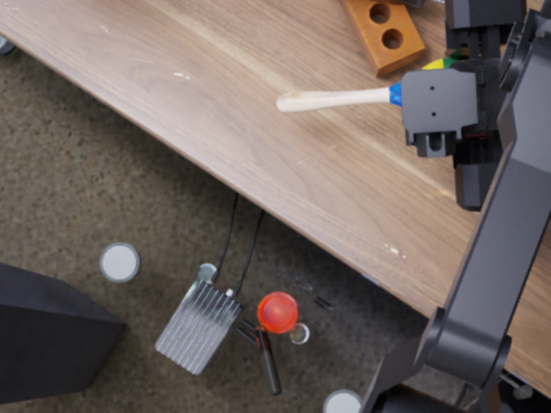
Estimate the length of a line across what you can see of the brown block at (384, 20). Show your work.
Physical size ≈ 5.9 cm
Edge pixels: (355, 35), (407, 10)
Size in pixels = √((407 − 355)² + (35 − 10)²) = 58 px
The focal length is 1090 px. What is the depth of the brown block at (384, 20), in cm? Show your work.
Depth = focal length × physical size ÷ size in pixels = 1090 × 5.9 ÷ 58 = 110.9 cm
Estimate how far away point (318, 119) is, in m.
1.084
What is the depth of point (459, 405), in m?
1.874
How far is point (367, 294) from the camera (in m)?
1.916
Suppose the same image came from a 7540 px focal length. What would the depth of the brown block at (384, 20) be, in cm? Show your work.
Depth = focal length × physical size ÷ size in pixels = 7540 × 5.9 ÷ 58 = 767.0 cm
